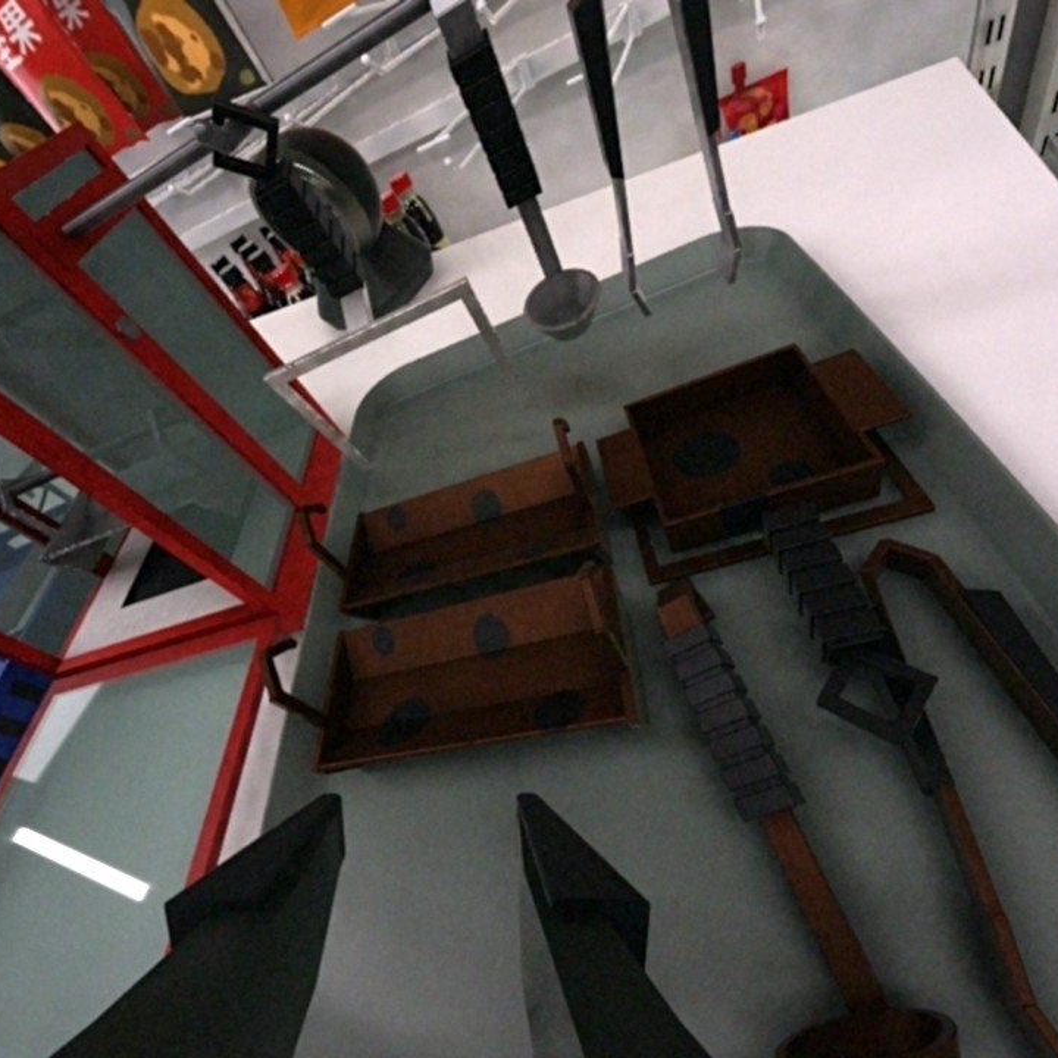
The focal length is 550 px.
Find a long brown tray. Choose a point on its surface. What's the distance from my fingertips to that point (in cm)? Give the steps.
Where the fingertips would meet: at (428, 842), depth ≈ 8.8 cm
Long brown tray: at (485, 666), depth ≈ 19.7 cm
Forward = object depth - fingertip depth = 19.7 - 8.8 = 10.9 cm
Right of the fingertips ≈ 0.9 cm
Down from the fingertips ≈ -0.1 cm
Straight-line distance = sqrt(forward^2 + right^2 + down^2) = sqrt(10.9^2 + 0.9^2 + (-0.1)^2) = 10.9 cm
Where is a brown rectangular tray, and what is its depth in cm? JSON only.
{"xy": [761, 460], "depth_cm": 21.4}
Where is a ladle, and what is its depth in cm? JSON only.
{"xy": [719, 701], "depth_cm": 15.2}
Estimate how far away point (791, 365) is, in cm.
22.6
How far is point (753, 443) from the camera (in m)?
0.22
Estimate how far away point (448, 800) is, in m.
0.19
